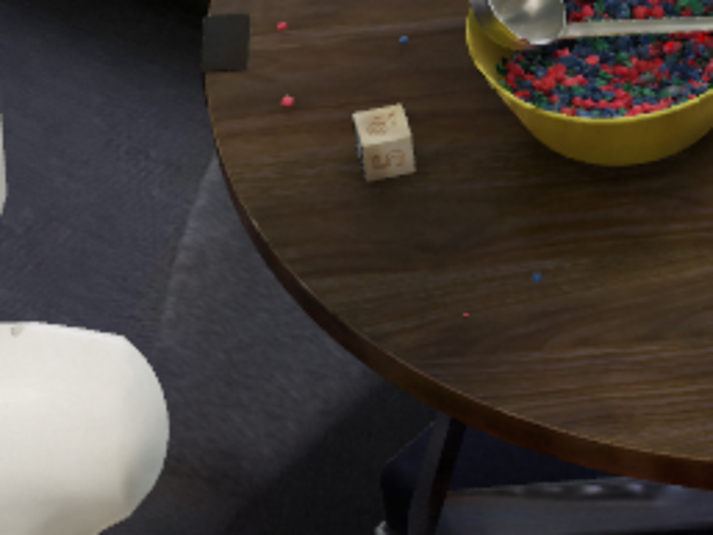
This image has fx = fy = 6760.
[INFO] farther target (the spot at pixel <126, 425>, the spot at pixel <506, 447>): the spot at pixel <506, 447>
[INFO] est. distance the spot at pixel <101, 386> to the spot at pixel <475, 9>: 0.57 metres
[INFO] measured depth of the spot at pixel <475, 9>: 3.93 metres
[INFO] the spot at pixel <647, 306> z-depth: 3.86 metres
[INFO] distance camera to the spot at pixel <101, 386>: 3.44 metres
[INFO] proximity winner the spot at pixel <245, 156> vs the spot at pixel <245, 372>: the spot at pixel <245, 156>
